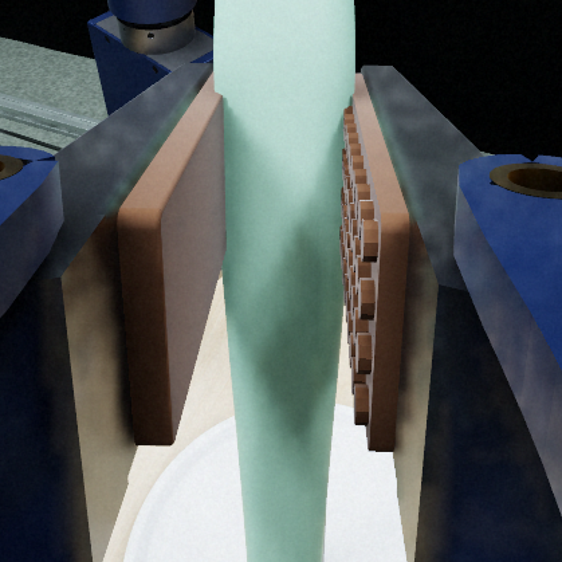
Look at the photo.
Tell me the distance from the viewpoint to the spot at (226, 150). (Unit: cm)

8.6 centimetres

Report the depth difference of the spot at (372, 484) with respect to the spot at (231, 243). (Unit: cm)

37.4 centimetres

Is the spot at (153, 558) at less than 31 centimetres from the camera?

no

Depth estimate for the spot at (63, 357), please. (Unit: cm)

4.2 centimetres

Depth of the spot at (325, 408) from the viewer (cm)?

10.1 centimetres

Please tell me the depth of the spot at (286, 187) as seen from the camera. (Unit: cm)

8.7 centimetres

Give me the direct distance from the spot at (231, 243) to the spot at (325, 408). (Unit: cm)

2.7 centimetres

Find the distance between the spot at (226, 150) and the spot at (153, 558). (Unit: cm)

40.0 centimetres

